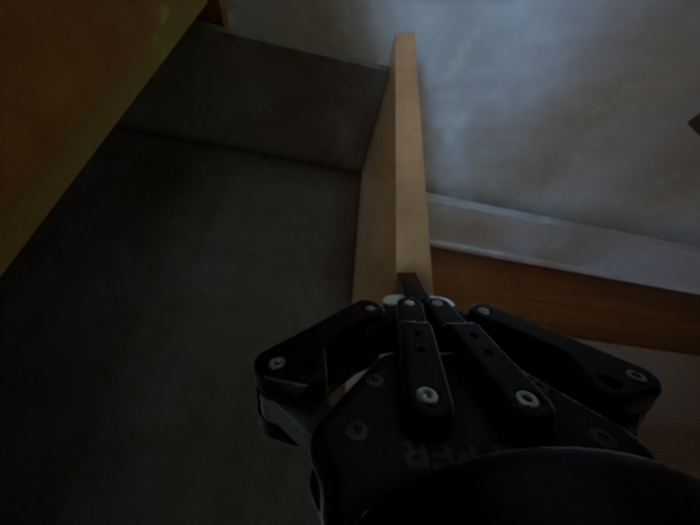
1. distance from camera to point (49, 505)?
roughly 23.4 cm
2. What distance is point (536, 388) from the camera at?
roughly 7.2 cm
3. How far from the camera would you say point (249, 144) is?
roughly 44.5 cm
